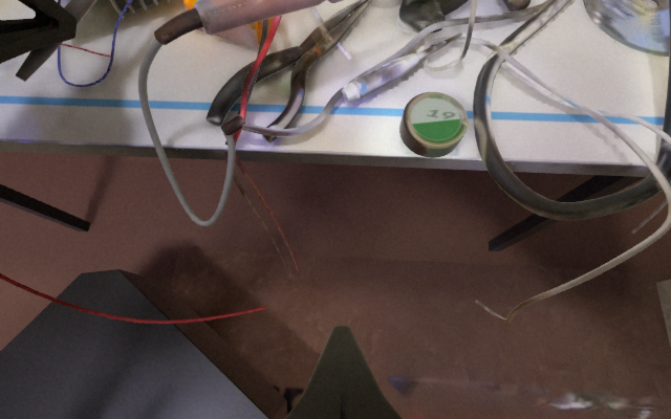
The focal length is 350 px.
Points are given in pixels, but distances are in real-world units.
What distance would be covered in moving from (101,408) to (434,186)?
1.024 m

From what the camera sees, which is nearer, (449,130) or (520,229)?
(449,130)

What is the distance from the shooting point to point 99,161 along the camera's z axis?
3.884 feet

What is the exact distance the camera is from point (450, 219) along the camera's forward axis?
42.98 inches

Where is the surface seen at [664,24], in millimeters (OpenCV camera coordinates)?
(304, -171, 322)

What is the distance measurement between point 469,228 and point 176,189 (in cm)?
95.6

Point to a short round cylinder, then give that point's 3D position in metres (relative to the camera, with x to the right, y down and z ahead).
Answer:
(430,128), at (0.072, -0.062, 0.263)

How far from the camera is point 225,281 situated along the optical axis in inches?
40.93

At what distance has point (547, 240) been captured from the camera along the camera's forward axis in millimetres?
1064

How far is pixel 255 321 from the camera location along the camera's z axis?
1000 millimetres

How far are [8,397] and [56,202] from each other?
2.071ft

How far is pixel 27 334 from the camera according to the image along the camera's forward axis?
76.3cm

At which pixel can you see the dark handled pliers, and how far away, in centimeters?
[317,45], 30.9 centimeters

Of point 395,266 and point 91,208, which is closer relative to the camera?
point 395,266

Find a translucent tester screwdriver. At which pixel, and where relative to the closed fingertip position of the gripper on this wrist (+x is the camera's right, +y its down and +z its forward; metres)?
(370,85), offset (0.027, -0.143, 0.186)

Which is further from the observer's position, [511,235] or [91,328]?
[511,235]

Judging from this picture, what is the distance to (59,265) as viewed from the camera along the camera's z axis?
1.067m

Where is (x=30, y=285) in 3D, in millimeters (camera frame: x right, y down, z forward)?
(-919, 229, 1049)

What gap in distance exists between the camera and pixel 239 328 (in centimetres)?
99.4

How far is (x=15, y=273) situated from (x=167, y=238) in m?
0.464
